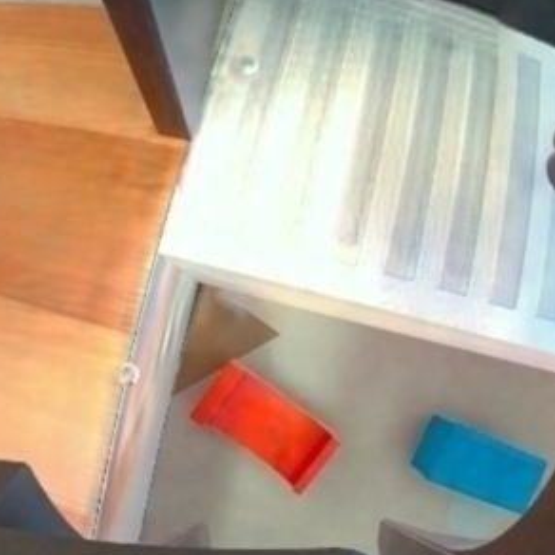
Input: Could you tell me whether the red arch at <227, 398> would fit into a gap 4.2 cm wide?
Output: yes
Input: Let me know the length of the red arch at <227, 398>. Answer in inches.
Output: 2.3 in
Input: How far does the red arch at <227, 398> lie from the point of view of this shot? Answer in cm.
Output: 21.5 cm
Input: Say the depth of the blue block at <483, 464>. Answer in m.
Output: 0.205 m
